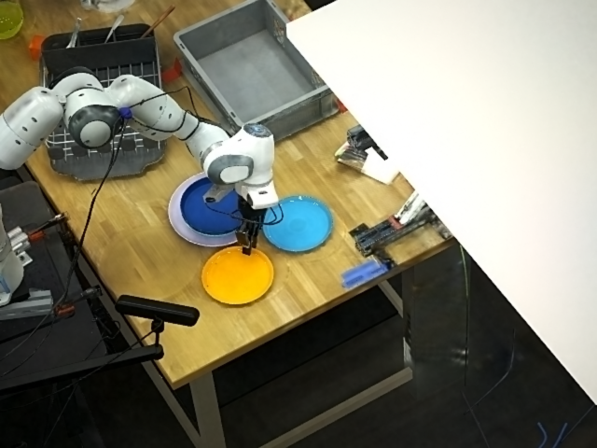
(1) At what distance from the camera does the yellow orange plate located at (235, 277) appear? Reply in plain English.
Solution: The yellow orange plate located at (235, 277) sits 14.0 ft from the camera.
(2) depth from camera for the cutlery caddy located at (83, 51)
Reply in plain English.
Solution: In camera coordinates, the cutlery caddy located at (83, 51) has a depth of 15.1 ft.
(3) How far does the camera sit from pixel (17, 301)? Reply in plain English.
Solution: The distance from the camera to pixel (17, 301) is 13.6 ft.
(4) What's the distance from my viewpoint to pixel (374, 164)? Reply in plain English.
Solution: Pixel (374, 164) is at a depth of 14.6 ft.
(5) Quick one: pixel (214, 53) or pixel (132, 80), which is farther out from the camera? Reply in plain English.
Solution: Depth comparison of pixel (132, 80) and pixel (214, 53): the farther is pixel (214, 53).
